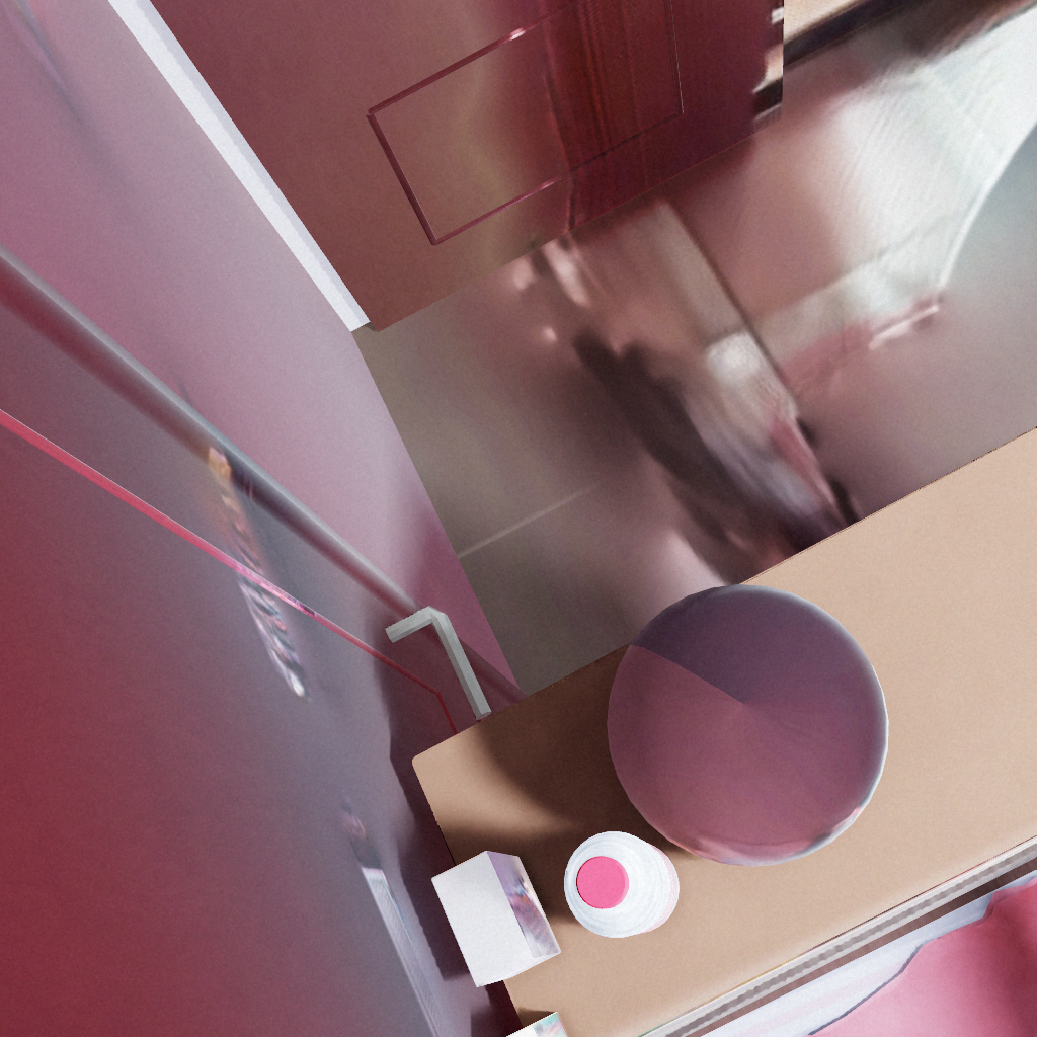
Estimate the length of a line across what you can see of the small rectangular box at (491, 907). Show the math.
Real size ≈ 9.0 cm
Endpoints: (469, 858), (520, 973)
Apparent size = √((520 - 469)² + (973 - 858)²) = 126 px
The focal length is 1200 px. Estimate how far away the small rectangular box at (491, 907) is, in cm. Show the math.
Depth = focal length × real size / apparent size = 1200 × 9.0 / 126 = 85.7 cm
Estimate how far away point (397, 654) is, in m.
1.227
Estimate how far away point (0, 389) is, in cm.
59.3
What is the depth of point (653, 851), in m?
0.773
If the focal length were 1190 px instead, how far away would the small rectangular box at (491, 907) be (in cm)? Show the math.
Depth = focal length × real size / apparent size = 1190 × 9.0 / 126 = 85.0 cm
